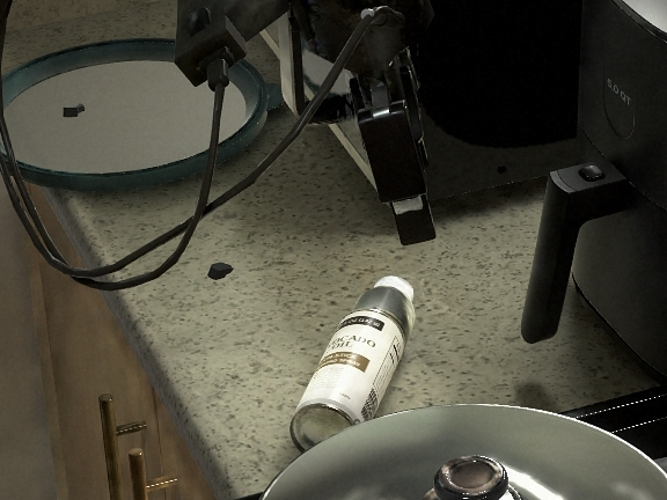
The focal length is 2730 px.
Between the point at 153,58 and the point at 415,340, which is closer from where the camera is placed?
the point at 415,340

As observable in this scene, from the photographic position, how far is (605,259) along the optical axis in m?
2.005

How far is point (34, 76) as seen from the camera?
8.029ft

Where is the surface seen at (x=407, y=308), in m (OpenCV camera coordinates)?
(0.055, 0.043, 2.028)

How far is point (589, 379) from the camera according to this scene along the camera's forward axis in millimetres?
2004

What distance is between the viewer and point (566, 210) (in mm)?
1933

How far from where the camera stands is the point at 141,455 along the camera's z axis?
7.246 ft

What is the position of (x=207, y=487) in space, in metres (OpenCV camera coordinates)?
(-0.098, 0.185, 2.128)

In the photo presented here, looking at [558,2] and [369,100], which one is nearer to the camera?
[369,100]

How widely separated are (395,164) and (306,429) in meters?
0.441

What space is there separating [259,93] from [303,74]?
2.96 inches

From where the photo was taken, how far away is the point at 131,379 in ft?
7.611

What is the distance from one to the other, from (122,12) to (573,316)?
67.5cm

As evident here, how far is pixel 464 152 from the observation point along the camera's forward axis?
2.176 meters

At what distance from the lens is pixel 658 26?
1849 mm

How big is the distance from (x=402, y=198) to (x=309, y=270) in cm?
62.1

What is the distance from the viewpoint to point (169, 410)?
2.033 m

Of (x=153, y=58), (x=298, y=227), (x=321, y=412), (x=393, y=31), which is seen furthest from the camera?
(x=153, y=58)

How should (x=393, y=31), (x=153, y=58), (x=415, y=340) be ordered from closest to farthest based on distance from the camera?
(x=393, y=31), (x=415, y=340), (x=153, y=58)

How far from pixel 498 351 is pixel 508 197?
0.747ft

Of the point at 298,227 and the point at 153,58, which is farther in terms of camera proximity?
the point at 153,58

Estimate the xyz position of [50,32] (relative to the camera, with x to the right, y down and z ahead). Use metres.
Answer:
(-0.262, -0.201, 2.533)

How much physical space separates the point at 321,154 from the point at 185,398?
1.212 ft
